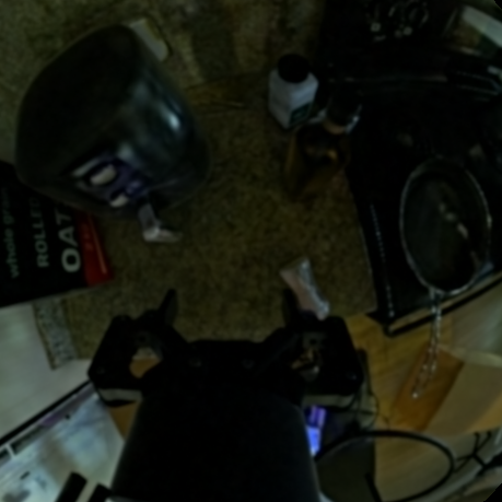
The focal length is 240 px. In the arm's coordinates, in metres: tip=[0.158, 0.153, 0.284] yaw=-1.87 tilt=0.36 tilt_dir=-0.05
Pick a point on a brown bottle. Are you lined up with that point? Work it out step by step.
Brown bottle: pixel (307, 155)
Spot straight below the gripper: (249, 267)
Offset right in the image ≈ 0.088 m
Offset up in the image ≈ 0.156 m
Image right, in the arm's axes = (cos(yaw), sin(yaw)) = (cos(-1.87), sin(-1.87)) = (-0.295, -0.956)
Image up, in the arm's axes = (-sin(yaw), cos(yaw)) = (0.956, -0.295)
Move = offset right * image right + offset up * image up = 0.088 * (-0.295, -0.956) + 0.156 * (0.956, -0.295) = (0.123, -0.130) m
New position = tip + move = (0.158, 0.153) + (0.123, -0.130) = (0.281, 0.023) m
Length of the move = sqrt(0.123^2 + (-0.130)^2) = 0.179 m
Lined up (within 0.02 m)? 0.179 >= 0.02, so no
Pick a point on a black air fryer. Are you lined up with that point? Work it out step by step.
Black air fryer: pixel (68, 137)
Spot straight below the gripper: (249, 267)
Offset right in the image ≈ -0.173 m
Offset up in the image ≈ 0.157 m
Image right, in the arm's axes = (cos(yaw), sin(yaw)) = (cos(-1.87), sin(-1.87)) = (-0.295, -0.956)
Image up, in the arm's axes = (-sin(yaw), cos(yaw)) = (0.956, -0.295)
Move = offset right * image right + offset up * image up = -0.173 * (-0.295, -0.956) + 0.157 * (0.956, -0.295) = (0.201, 0.119) m
New position = tip + move = (0.158, 0.153) + (0.201, 0.119) = (0.359, 0.272) m
Length of the move = sqrt(0.201^2 + 0.119^2) = 0.234 m
Lined up (within 0.02 m)? 0.234 >= 0.02, so no
